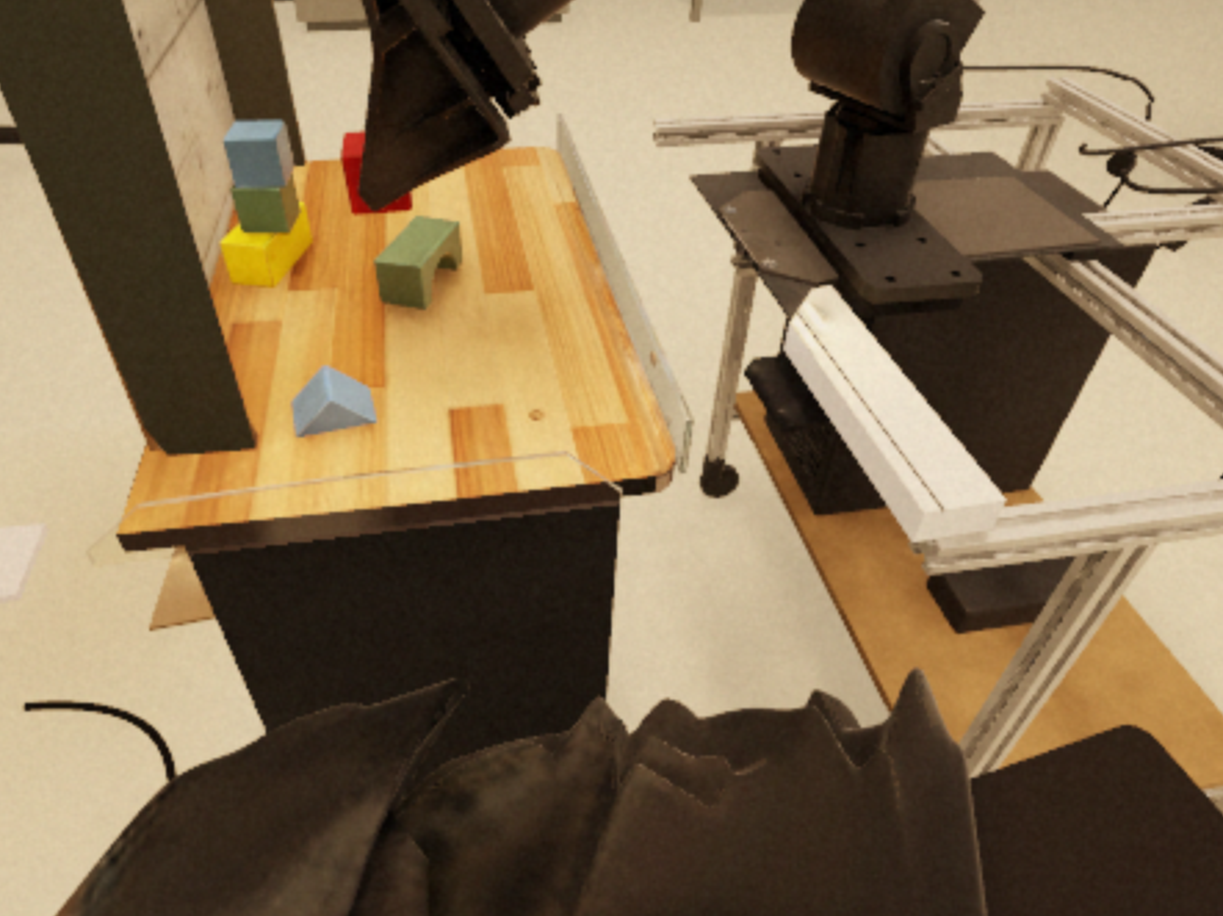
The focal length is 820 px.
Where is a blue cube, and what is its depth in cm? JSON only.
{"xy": [272, 164], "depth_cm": 47.1}
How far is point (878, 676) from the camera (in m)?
0.723
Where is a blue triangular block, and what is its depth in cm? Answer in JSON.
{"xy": [341, 397], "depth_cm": 40.2}
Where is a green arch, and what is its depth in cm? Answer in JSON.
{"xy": [421, 236], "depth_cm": 49.6}
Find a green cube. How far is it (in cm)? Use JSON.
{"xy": [258, 200], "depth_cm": 48.4}
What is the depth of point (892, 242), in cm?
49.7
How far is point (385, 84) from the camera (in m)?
0.354
